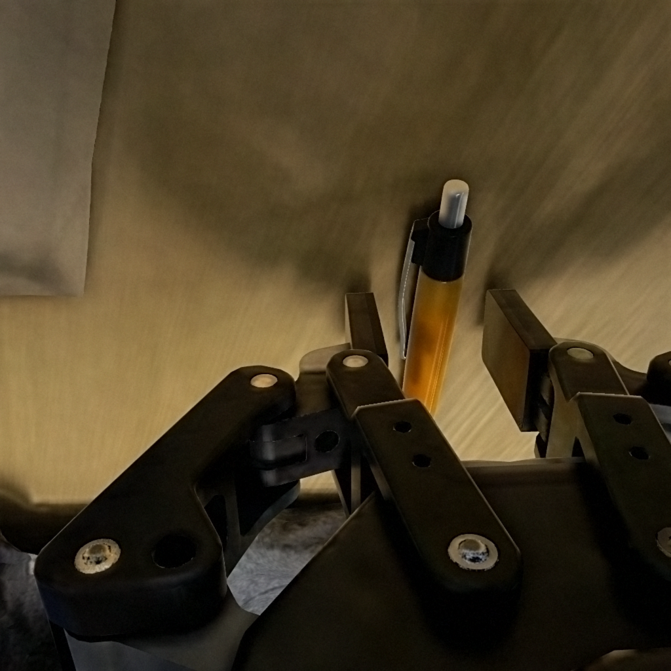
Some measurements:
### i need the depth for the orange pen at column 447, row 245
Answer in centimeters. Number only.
14.7

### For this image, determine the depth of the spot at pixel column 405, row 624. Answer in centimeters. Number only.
7.4

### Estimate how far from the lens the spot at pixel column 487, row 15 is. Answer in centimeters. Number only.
12.2

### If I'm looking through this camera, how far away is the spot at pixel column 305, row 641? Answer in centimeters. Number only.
7.2

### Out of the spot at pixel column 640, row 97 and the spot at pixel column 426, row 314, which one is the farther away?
spot at pixel column 426, row 314

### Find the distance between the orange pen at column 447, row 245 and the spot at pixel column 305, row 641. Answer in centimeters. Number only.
9.8

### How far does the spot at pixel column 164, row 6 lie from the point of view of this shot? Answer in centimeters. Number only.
11.8

